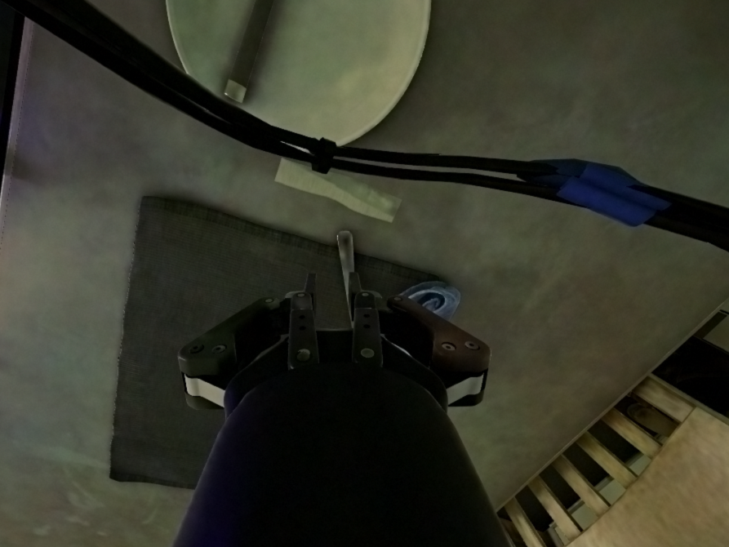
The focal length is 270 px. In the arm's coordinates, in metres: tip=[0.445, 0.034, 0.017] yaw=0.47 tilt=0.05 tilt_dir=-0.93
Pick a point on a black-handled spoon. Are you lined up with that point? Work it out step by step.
Black-handled spoon: at (262, 8)
Spot straight below the gripper: (331, 250)
Gap right in the picture ≈ -0.053 m
Gap up in the picture ≈ 0.201 m
Picture right, in the arm's axes = (cos(yaw), sin(yaw)) = (cos(0.47), sin(0.47)) = (0.892, 0.453)
Picture up, in the arm's axes = (-sin(yaw), cos(yaw)) = (-0.453, 0.892)
Move = gap right · picture right + gap up · picture up = -0.053 · (0.892, 0.453) + 0.201 · (-0.453, 0.892) = (-0.138, 0.155) m
Goal = tip + move = (0.445, 0.034) + (-0.138, 0.155) = (0.307, 0.189) m
Distance to move = √((-0.138)² + 0.155²) = 0.208 m
Lined up (within 0.02 m)? 0.208 ≥ 0.02, so no
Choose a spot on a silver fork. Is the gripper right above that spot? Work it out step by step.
Silver fork: at (348, 267)
Spot straight below the gripper: (331, 250)
Gap right in the picture ≈ 0.017 m
Gap up in the picture ≈ -0.017 m
Picture right, in the arm's axes = (cos(yaw), sin(yaw)) = (cos(0.47), sin(0.47)) = (0.892, 0.453)
Picture up, in the arm's axes = (-sin(yaw), cos(yaw)) = (-0.453, 0.892)
Move = gap right · picture right + gap up · picture up = 0.017 · (0.892, 0.453) + (-0.017) · (-0.453, 0.892) = (0.023, -0.007) m
Goal = tip + move = (0.445, 0.034) + (0.023, -0.007) = (0.468, 0.027) m
Distance to move = √(0.023² + (-0.007)²) = 0.024 m
Lined up (within 0.02 m)? 0.024 ≥ 0.02, so no
